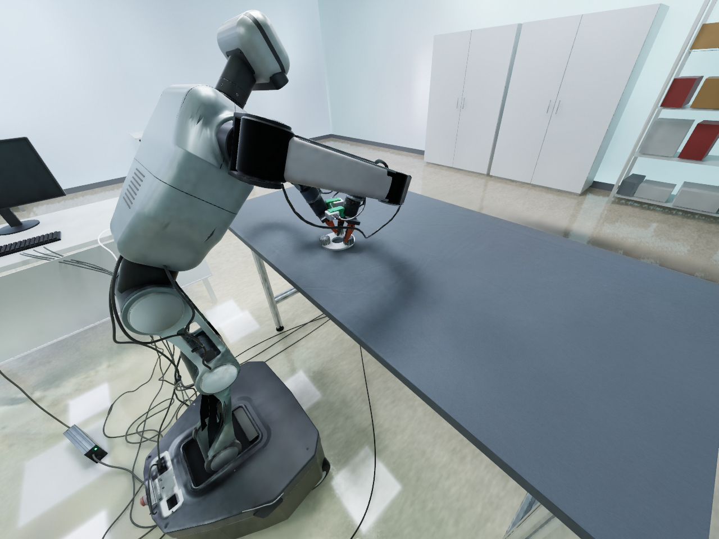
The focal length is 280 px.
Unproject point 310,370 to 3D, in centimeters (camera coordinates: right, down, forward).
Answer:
(-29.3, 60.7, 168.3)

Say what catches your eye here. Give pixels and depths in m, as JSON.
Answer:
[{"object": "charger", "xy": [78, 439], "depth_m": 1.326}, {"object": "keyboard", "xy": [9, 247], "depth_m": 1.492}]

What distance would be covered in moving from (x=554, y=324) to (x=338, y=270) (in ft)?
2.094

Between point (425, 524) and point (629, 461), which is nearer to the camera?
point (629, 461)

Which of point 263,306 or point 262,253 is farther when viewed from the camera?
point 263,306

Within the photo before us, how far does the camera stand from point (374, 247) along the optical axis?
107.9 centimetres

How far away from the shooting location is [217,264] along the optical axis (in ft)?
8.806

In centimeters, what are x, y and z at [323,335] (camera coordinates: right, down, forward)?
(-24.6, 44.9, 189.9)

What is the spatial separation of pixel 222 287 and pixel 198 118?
2118 mm

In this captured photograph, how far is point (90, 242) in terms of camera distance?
1.554 meters

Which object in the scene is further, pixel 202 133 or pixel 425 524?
pixel 425 524

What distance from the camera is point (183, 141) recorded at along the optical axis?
1.627 feet

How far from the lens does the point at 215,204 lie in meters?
0.563

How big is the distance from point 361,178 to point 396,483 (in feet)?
4.193

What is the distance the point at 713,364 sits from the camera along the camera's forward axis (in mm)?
610

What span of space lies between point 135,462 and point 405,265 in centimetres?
156.6

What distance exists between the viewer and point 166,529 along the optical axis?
86.8 centimetres

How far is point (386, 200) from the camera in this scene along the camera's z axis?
2.302ft
